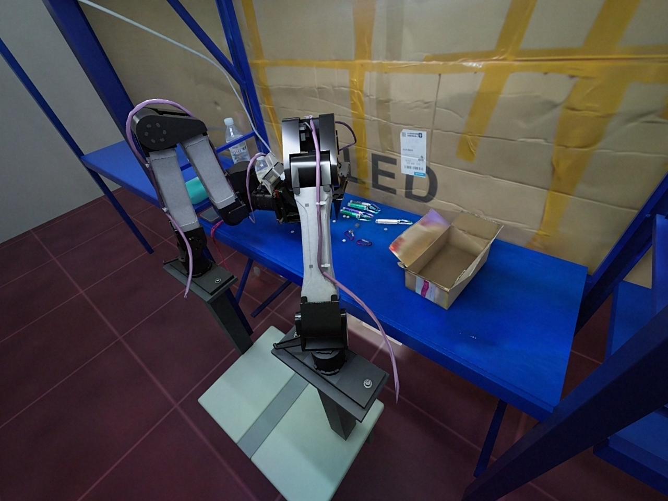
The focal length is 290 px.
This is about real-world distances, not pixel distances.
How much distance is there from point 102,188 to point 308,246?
187.6cm

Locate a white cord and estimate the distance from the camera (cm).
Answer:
(136,23), 69.3 cm

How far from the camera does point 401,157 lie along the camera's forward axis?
32.71 inches

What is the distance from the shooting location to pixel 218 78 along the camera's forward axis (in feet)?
3.624

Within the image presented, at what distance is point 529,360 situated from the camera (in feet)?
1.785

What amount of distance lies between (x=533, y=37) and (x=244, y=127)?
3.238 feet

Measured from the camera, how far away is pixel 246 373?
3.261ft

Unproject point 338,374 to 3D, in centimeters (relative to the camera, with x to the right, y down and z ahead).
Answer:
(0.8, 23.2, 54.2)

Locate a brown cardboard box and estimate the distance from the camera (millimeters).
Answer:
[442, 246], 775 millimeters

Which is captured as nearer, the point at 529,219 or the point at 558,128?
the point at 558,128

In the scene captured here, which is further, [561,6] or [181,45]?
[181,45]

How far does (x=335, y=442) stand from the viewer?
32.15 inches

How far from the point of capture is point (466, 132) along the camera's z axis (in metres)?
0.677

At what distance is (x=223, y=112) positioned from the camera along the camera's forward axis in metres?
1.215

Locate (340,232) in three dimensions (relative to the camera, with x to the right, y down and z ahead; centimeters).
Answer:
(1.8, -5.5, 88.3)

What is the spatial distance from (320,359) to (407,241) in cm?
34.3

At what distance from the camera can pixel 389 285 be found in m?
0.712

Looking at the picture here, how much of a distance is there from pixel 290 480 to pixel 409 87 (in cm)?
104.7

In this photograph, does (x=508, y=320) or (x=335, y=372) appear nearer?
(x=335, y=372)
